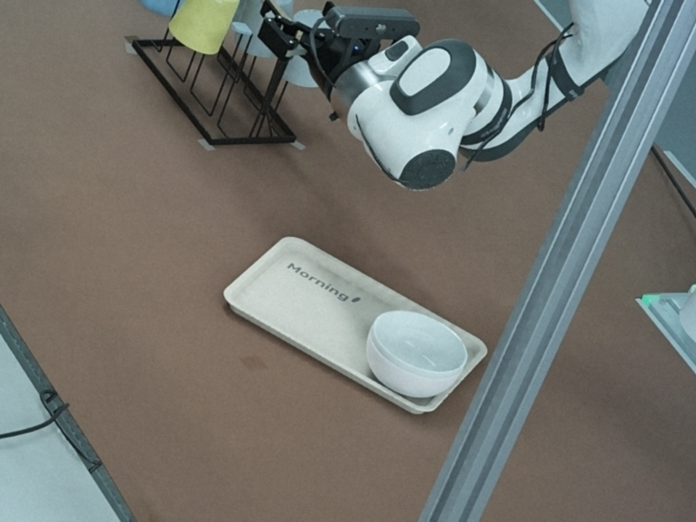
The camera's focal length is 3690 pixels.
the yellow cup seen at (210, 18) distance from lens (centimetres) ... 478
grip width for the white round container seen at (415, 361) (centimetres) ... 12
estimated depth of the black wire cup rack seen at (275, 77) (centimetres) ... 477
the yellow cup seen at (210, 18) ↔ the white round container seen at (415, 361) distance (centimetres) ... 58
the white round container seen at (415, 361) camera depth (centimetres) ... 448
